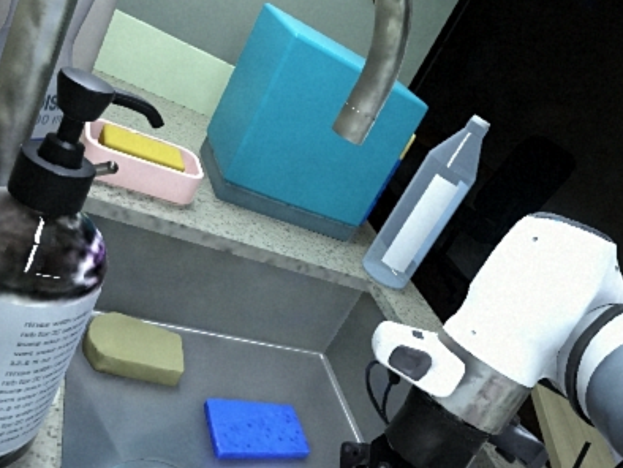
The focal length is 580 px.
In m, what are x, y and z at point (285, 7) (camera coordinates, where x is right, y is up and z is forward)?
(-0.042, 0.394, 1.044)

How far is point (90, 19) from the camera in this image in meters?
0.760

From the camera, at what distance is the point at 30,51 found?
0.305 metres

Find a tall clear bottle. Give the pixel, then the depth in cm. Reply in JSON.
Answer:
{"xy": [430, 207], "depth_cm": 75.8}

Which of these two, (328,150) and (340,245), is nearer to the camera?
(328,150)

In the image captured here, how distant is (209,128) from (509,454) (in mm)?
616

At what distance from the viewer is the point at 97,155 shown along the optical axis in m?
0.649

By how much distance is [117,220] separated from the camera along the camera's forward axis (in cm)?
65.3

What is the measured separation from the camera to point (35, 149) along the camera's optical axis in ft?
0.898

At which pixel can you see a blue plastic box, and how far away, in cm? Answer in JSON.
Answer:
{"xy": [302, 75], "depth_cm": 72.6}

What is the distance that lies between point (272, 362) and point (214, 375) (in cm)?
10.1

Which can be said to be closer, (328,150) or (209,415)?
(209,415)

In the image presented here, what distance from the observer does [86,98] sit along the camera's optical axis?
0.843 ft

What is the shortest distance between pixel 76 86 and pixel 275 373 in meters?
0.584

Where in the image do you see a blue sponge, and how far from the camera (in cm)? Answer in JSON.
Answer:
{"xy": [249, 430], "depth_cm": 64.9}

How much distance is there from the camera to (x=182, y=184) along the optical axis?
0.691 metres

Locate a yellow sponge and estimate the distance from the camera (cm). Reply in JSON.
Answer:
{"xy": [158, 362], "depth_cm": 65.8}

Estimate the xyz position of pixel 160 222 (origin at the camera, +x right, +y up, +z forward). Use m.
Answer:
(-0.166, 0.012, 0.668)

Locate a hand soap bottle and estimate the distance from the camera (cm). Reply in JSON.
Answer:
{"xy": [38, 288], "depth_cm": 26.8}

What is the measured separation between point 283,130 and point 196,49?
36.4 centimetres

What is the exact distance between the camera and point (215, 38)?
3.414 feet

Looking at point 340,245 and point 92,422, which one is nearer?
point 92,422
